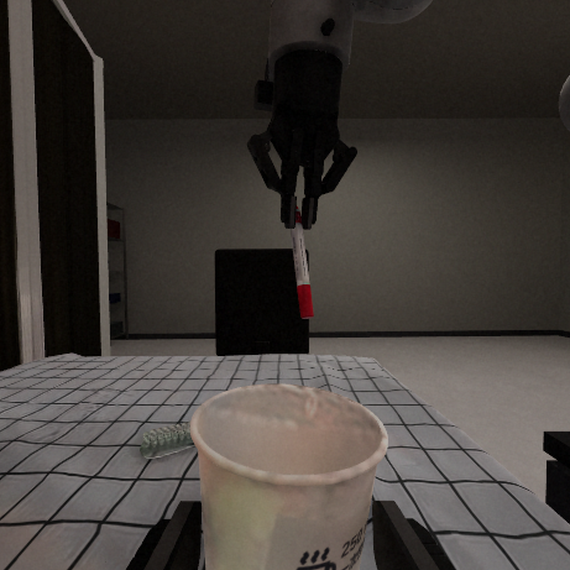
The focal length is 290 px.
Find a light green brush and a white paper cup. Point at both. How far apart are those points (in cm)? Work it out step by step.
Light green brush: at (155, 446), depth ≈ 27.8 cm
White paper cup: at (292, 548), depth ≈ 8.4 cm
Gap in the image plane ≈ 14.3 cm
Depth gap = 27.8 - 8.4 = 19.4 cm
Distance = sqrt(gap in the image plane^2 + depth gap^2) = sqrt(14.3^2 + 19.4^2) = 24.1 cm
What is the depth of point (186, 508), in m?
0.097
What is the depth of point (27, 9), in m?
0.781
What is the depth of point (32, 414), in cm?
36.3
